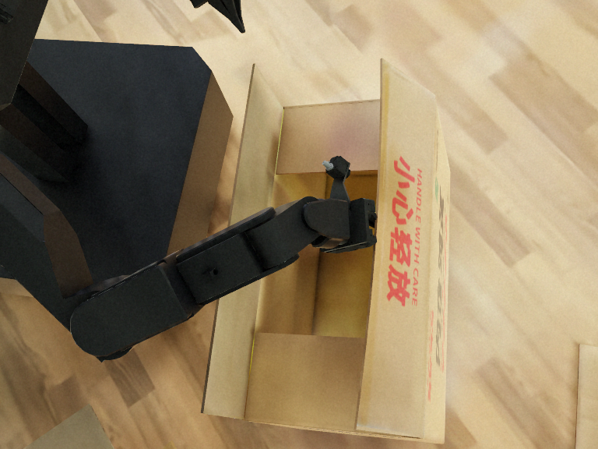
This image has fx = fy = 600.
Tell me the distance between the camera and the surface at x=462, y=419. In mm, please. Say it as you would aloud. one thousand two hundred eighty-one millimetres
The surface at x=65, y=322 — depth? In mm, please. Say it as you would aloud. eight hundred thirty-seven millimetres
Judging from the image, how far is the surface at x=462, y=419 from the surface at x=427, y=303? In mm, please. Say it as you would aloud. four hundred thirty-two millimetres
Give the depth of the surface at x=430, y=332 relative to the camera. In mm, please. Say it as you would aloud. one thousand three millimetres
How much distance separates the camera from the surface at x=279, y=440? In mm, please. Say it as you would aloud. one thousand three hundred twenty millimetres
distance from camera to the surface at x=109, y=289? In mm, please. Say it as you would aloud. seven hundred ninety-eight millimetres
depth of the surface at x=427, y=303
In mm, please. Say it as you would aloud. nine hundred eighty-eight millimetres
